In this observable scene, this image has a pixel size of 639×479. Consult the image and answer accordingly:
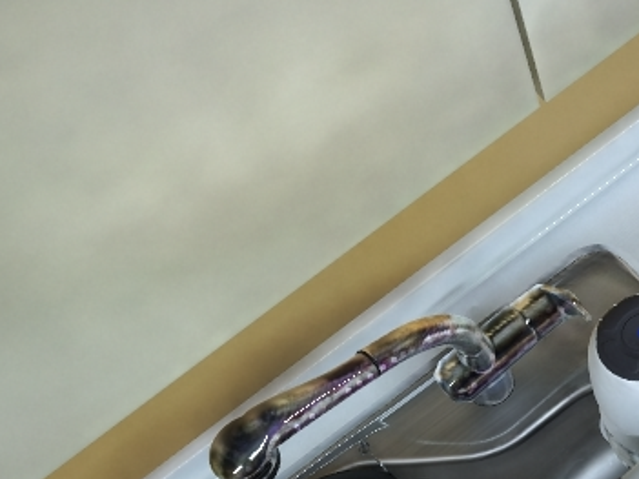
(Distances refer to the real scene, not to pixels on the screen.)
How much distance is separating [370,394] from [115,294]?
2.720 ft

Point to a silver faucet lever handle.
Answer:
(543,306)

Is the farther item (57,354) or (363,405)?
(363,405)

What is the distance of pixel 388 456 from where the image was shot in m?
1.409

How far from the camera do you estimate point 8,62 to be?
509 millimetres

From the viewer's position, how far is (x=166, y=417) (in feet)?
4.413

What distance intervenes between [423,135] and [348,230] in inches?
2.46

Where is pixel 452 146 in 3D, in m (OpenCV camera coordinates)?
(0.068, -0.047, 0.703)

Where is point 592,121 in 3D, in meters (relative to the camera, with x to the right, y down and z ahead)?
(0.279, -0.121, 1.407)

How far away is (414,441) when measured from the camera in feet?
4.620

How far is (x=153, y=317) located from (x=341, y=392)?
52.3 cm

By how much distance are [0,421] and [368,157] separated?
0.216 meters

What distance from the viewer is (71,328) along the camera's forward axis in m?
0.634

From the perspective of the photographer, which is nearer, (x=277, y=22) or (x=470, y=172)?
(x=277, y=22)

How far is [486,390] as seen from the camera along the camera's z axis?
1358mm

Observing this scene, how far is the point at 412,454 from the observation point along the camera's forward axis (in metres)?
1.403

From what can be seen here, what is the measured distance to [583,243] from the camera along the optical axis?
1.449 m

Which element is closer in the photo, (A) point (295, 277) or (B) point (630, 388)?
(A) point (295, 277)
